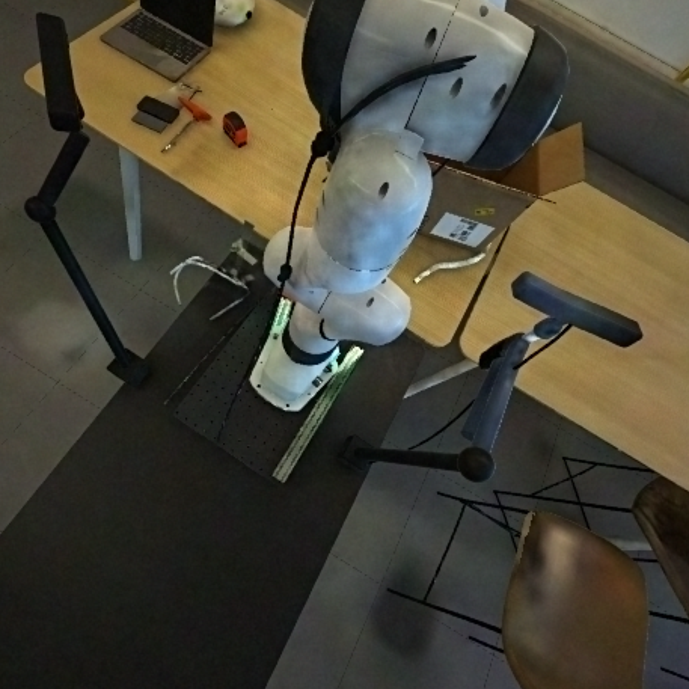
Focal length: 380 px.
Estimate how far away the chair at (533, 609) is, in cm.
116.2
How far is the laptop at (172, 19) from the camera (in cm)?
131.4
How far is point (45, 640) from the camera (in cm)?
69.7
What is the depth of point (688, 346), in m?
1.23
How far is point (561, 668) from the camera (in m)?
1.06
